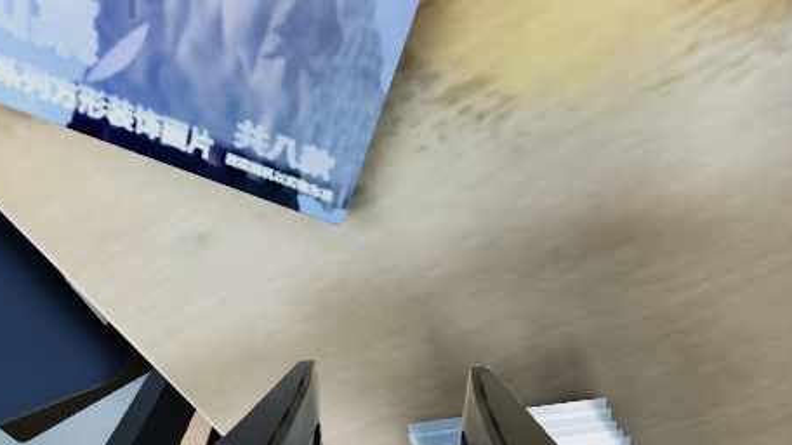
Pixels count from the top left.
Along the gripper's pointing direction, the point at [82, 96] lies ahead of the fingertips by 55 mm.
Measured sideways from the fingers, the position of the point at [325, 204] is 19 mm left.
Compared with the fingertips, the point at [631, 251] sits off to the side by 79 mm right.
